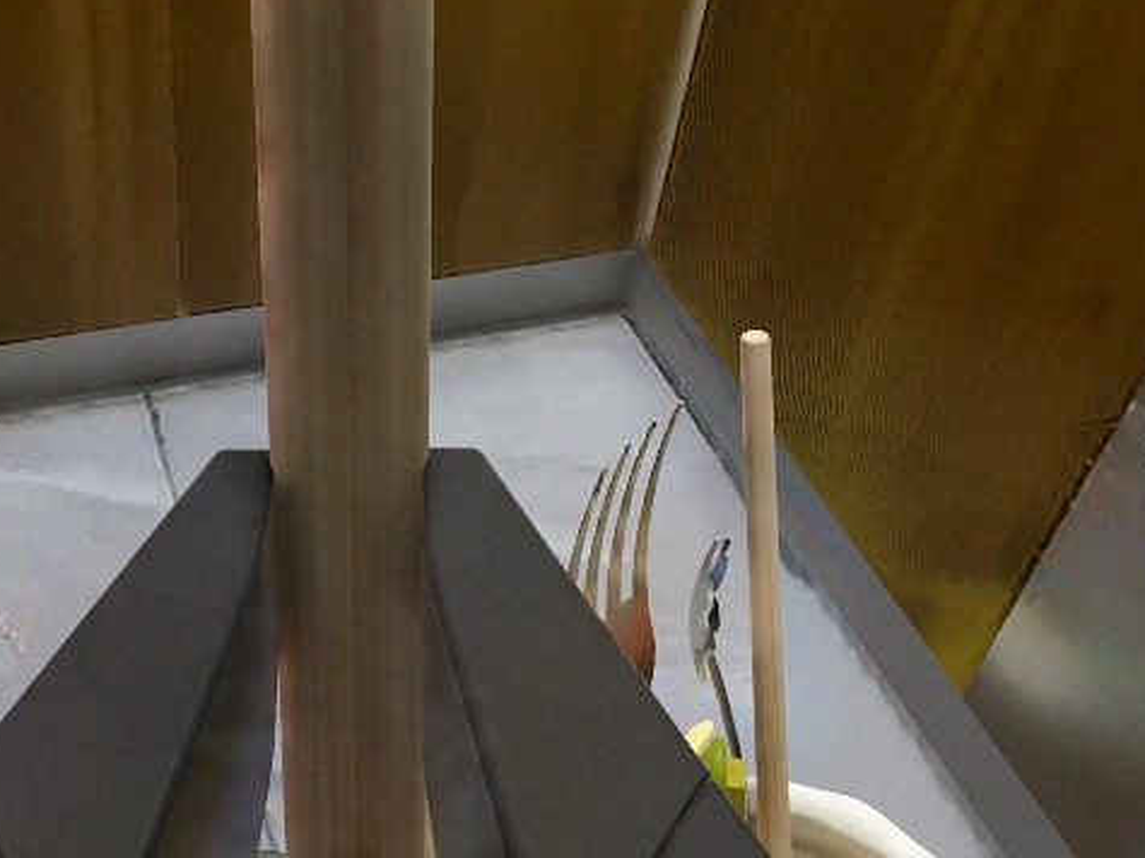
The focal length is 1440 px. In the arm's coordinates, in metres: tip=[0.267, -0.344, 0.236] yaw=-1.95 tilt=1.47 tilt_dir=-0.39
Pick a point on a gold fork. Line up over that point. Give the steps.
Gold fork: pixel (618, 620)
Where the gripper would land: below the image
Gap right in the image ≈ 0.049 m
Gap up in the image ≈ 0.082 m
Image right, in the arm's axes = (cos(yaw), sin(yaw)) = (cos(-1.95), sin(-1.95)) = (-0.370, -0.929)
Image up, in the arm's axes = (-sin(yaw), cos(yaw)) = (0.929, -0.370)
Move = gap right × image right + gap up × image up = 0.049 × (-0.370, -0.929) + 0.082 × (0.929, -0.370) = (0.058, -0.076) m
New position = tip + move = (0.267, -0.344) + (0.058, -0.076) = (0.325, -0.420) m
Length of the move = √(0.058² + (-0.076)²) = 0.096 m
Lined up already (within 0.02 m)? 0.096 ≥ 0.02, so no
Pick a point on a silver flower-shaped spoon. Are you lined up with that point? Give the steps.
Silver flower-shaped spoon: pixel (700, 618)
Where the gripper would land: below the image
Gap right in the image ≈ 0.068 m
Gap up in the image ≈ 0.092 m
Image right, in the arm's axes = (cos(yaw), sin(yaw)) = (cos(-1.95), sin(-1.95)) = (-0.370, -0.929)
Image up, in the arm's axes = (-sin(yaw), cos(yaw)) = (0.929, -0.370)
Move = gap right × image right + gap up × image up = 0.068 × (-0.370, -0.929) + 0.092 × (0.929, -0.370) = (0.060, -0.097) m
New position = tip + move = (0.267, -0.344) + (0.060, -0.097) = (0.327, -0.441) m
Length of the move = √(0.060² + (-0.097)²) = 0.114 m
Lined up (within 0.02 m)? 0.114 ≥ 0.02, so no
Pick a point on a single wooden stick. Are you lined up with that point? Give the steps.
Single wooden stick: pixel (762, 403)
Where the gripper would land: below the image
Gap right in the image ≈ 0.071 m
Gap up in the image ≈ 0.101 m
Image right, in the arm's axes = (cos(yaw), sin(yaw)) = (cos(-1.95), sin(-1.95)) = (-0.370, -0.929)
Image up, in the arm's axes = (-sin(yaw), cos(yaw)) = (0.929, -0.370)
Move = gap right × image right + gap up × image up = 0.071 × (-0.370, -0.929) + 0.101 × (0.929, -0.370) = (0.068, -0.103) m
New position = tip + move = (0.267, -0.344) + (0.068, -0.103) = (0.335, -0.447) m
Length of the move = √(0.068² + (-0.103)²) = 0.123 m
Lined up (within 0.02 m)? 0.123 ≥ 0.02, so no
